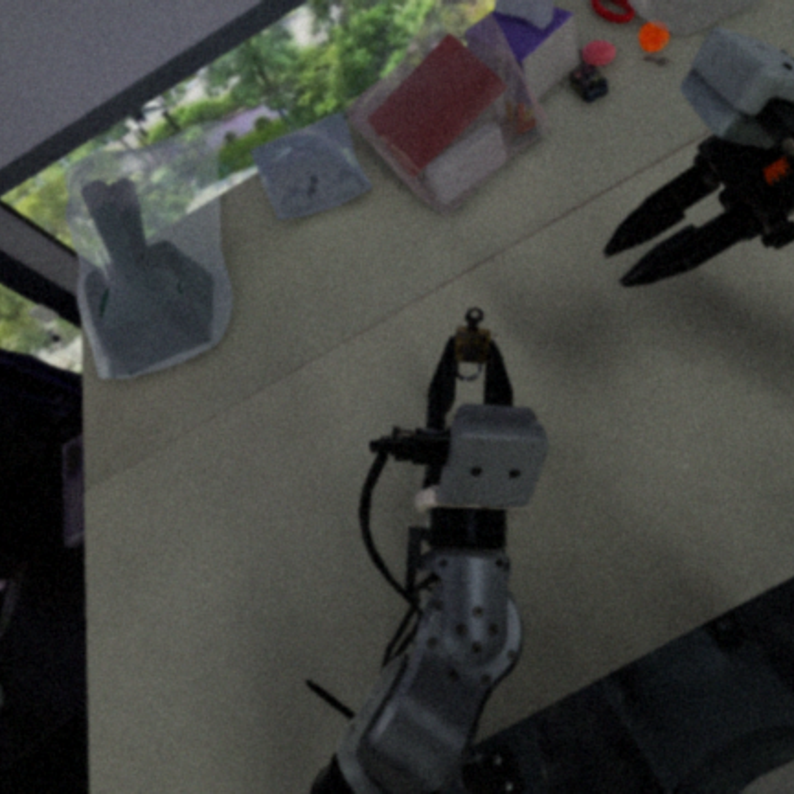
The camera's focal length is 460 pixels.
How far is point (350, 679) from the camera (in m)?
0.384
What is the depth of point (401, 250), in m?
0.576
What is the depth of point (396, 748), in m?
0.225
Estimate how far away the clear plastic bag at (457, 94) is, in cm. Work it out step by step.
True span: about 19.2 cm
Endpoints: (384, 157), (510, 50)
Apparent span = sqrt((510 - 384)^2 + (157 - 50)^2) = 165 px
Distance = focal length * true span / apparent span = 460 * 19.2 / 165 = 53.5 cm
